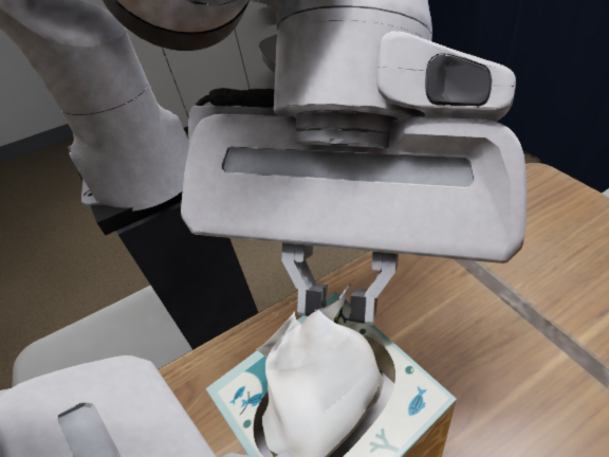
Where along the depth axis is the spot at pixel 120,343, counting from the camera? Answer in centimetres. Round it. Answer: 109cm
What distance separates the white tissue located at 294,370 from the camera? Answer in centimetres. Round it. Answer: 23cm
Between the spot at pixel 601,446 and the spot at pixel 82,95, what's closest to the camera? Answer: the spot at pixel 601,446
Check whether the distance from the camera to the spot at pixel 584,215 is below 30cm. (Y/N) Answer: N
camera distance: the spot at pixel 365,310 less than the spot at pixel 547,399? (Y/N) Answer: Y
